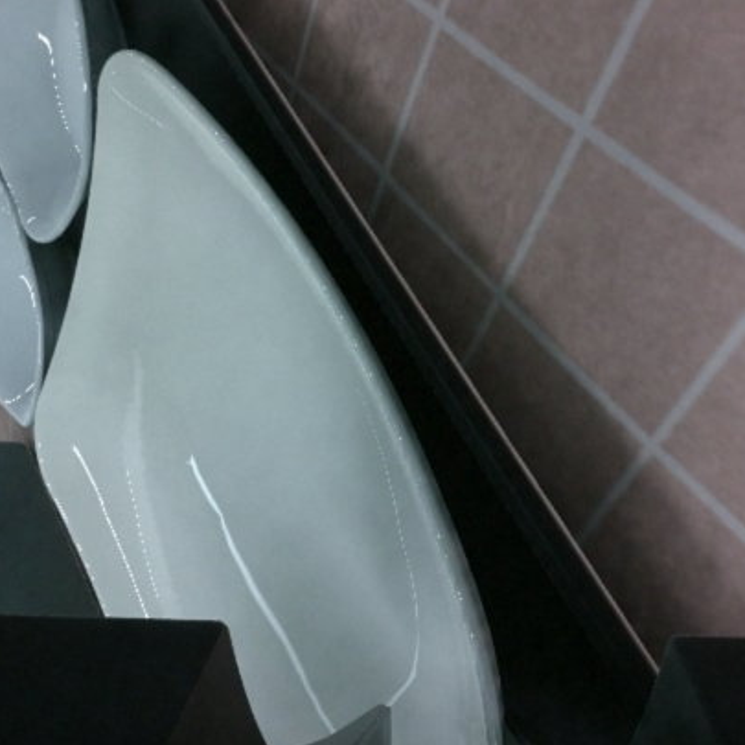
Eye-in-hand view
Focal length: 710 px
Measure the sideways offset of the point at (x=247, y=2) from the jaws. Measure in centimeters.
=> Left: 6.3 centimeters.
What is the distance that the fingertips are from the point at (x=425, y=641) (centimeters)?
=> About 2.2 centimeters.
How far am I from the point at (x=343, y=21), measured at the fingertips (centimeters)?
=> About 17.0 centimeters.
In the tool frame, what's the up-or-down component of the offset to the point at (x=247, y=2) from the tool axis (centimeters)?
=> Up: 14.4 centimeters.
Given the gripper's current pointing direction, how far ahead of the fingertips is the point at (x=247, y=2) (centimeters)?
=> About 13.3 centimeters.
